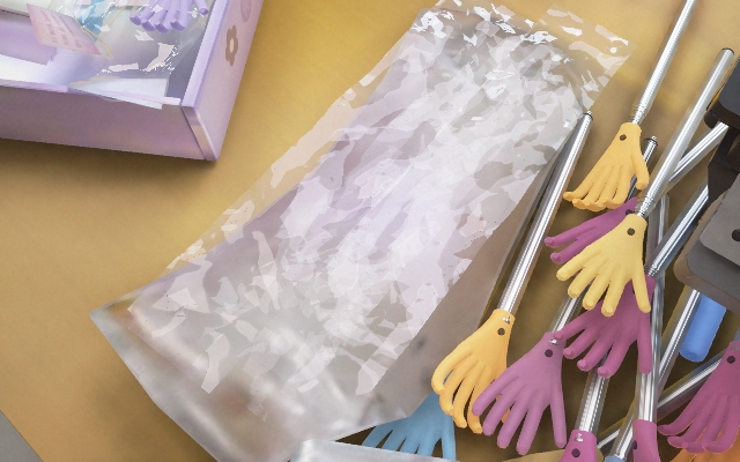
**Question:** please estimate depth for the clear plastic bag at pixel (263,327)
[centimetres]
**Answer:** 32.9 cm.

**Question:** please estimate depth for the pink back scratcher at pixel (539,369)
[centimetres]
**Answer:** 34.4 cm.

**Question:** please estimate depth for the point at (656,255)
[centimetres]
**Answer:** 35.6 cm.

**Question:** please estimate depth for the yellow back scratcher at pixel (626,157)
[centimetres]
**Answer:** 39.1 cm.

